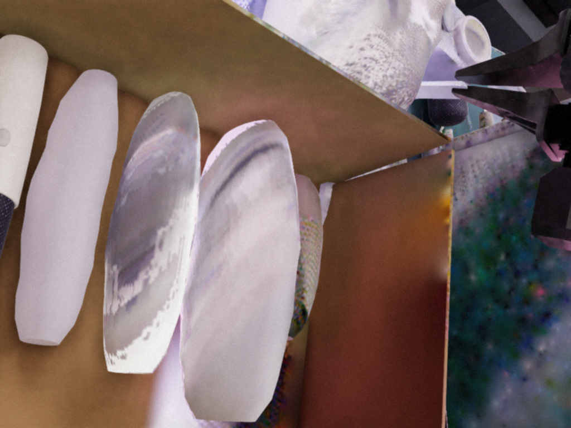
Guess how far point 19,259 is from the lens.
Options: 15 centimetres | 31 centimetres
Answer:
31 centimetres
Range to the white elongated oval slab at 228,247?
Options: 32 centimetres | 48 centimetres
Answer:
32 centimetres
Checking: how far is point 17,98 from my camera right now?
Options: 20 centimetres | 14 centimetres | 30 centimetres
Answer:
30 centimetres
So how far away from us is point 247,90 in this picture?
Options: 13 centimetres | 35 centimetres | 57 centimetres | 21 centimetres
Answer:
35 centimetres
